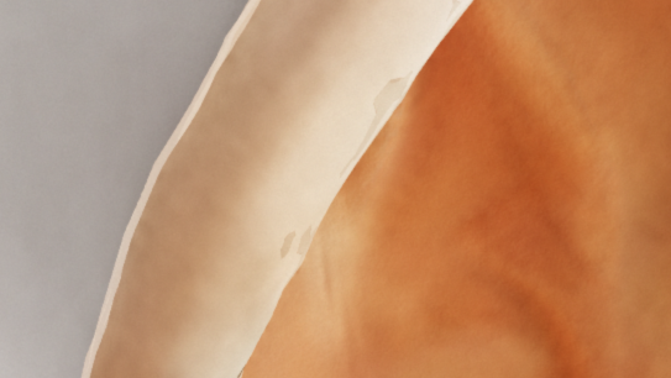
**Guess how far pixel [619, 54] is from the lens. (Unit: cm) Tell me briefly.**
12.4 cm, roughly.

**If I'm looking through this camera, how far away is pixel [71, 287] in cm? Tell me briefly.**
13.3 cm, roughly.

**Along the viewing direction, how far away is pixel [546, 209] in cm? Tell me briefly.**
It's 13.8 cm away.

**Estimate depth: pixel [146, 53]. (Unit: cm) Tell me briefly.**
12.5 cm from the camera.

